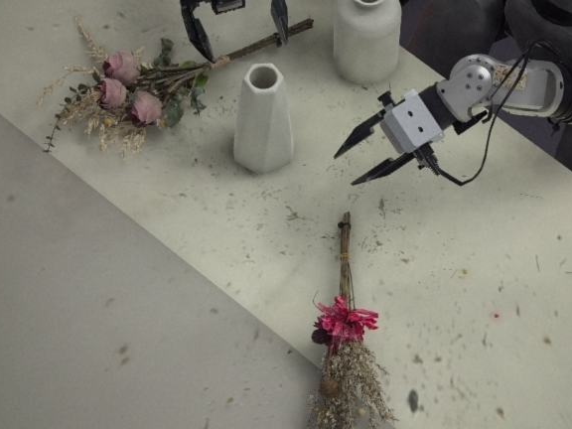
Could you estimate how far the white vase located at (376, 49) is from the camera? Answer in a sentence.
The white vase located at (376, 49) appears at a camera distance of 2.85 m.

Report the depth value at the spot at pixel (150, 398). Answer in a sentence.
In camera coordinates, the spot at pixel (150, 398) has a depth of 2.70 m.

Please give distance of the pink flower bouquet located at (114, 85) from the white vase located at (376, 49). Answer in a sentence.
The distance of the pink flower bouquet located at (114, 85) from the white vase located at (376, 49) is about 0.30 m.

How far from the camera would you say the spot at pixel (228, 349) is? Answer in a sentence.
The spot at pixel (228, 349) has a depth from the camera of 2.73 m.

